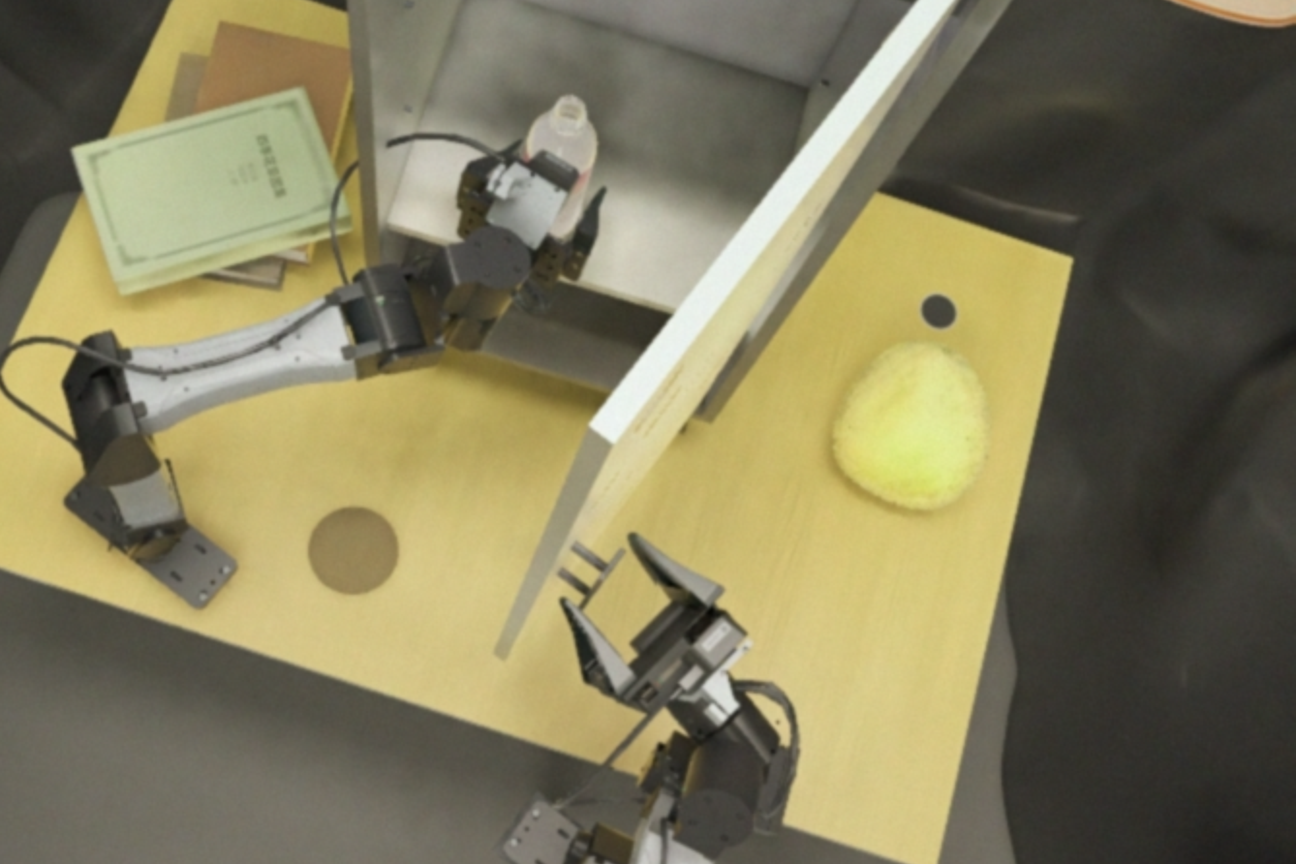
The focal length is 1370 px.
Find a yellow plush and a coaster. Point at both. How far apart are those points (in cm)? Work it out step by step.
Yellow plush: pixel (892, 405), depth ≈ 155.7 cm
Coaster: pixel (365, 543), depth ≈ 156.8 cm
Difference across the image ≈ 61.9 cm
Depth difference = 156.8 - 155.7 = 1.1 cm
Total distance = √(difference across the image² + depth difference²) = √(61.9² + 1.1²) = 61.9 cm
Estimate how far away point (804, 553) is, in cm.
162.3
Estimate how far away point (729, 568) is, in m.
1.609
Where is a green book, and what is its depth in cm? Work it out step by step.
Position in the image: (196, 210)
Edge pixels: (95, 222), (329, 155)
Apparent size = √((329 - 95)² + (222 - 155)²) = 243 px
Actual size ≈ 26.8 cm
Distance = focal length × actual size / apparent size = 1370 × 26.8 / 243 = 151.1 cm
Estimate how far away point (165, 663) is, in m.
2.250
